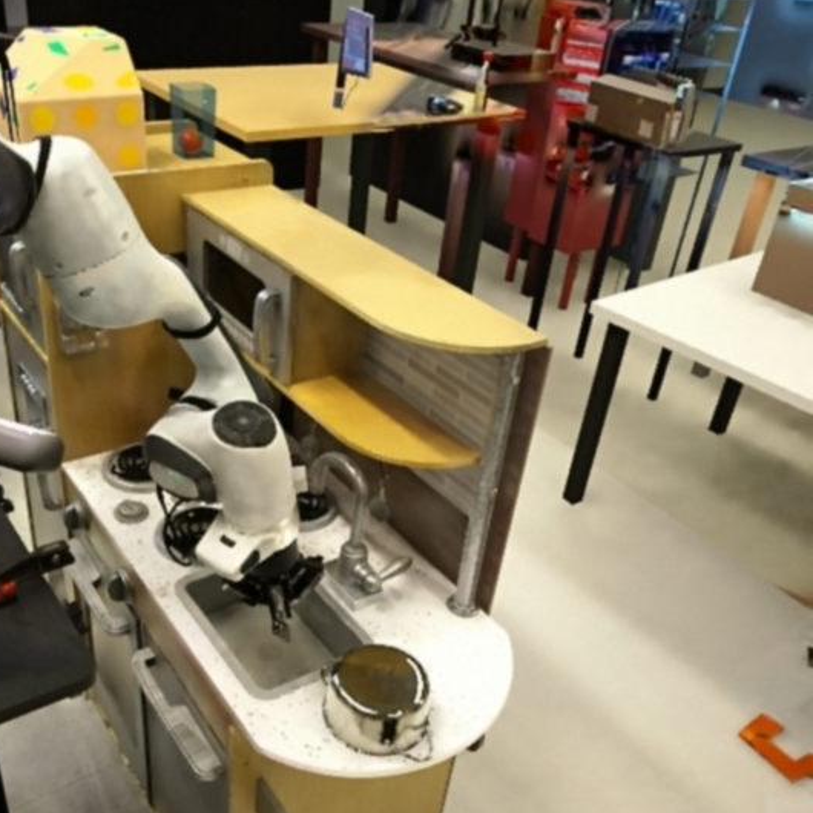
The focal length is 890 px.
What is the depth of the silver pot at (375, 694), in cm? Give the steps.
Physical size ≈ 12.9 cm
Edges: (374, 644), (379, 756)
Size in pixels = sqrt((379 - 374)^2 + (756 - 644)^2) = 112 px
Depth = focal length * physical size / size in pixels = 890 * 12.9 / 112 = 102.5 cm
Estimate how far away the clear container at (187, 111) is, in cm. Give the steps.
Physical size ≈ 12.4 cm
Edges: (192, 81), (192, 159)
Size in pixels = 159 - 81 = 78 px
Depth = focal length * physical size / size in pixels = 890 * 12.4 / 78 = 141.5 cm
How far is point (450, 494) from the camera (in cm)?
119.1
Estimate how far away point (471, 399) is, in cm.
110.3
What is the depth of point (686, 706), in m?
1.870
